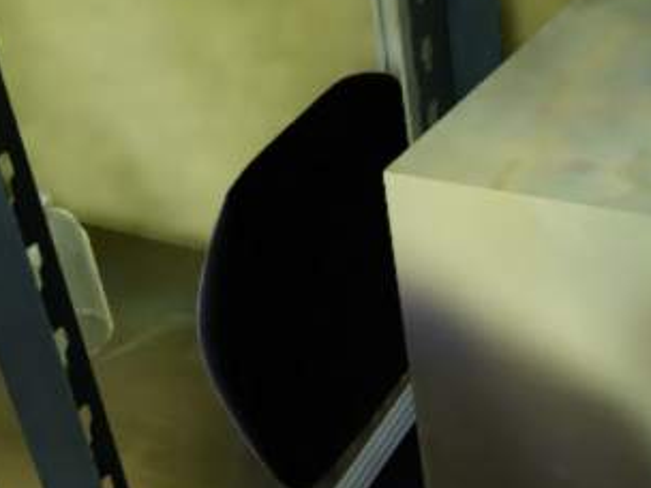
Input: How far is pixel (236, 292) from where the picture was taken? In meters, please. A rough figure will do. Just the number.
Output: 0.71
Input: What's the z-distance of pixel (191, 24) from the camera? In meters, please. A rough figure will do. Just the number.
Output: 0.90
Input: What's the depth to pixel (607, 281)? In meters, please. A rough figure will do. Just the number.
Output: 0.52
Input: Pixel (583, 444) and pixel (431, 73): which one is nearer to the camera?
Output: pixel (583, 444)
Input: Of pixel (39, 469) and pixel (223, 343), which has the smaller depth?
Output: pixel (39, 469)
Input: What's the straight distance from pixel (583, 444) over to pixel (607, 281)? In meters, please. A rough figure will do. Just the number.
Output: 0.08
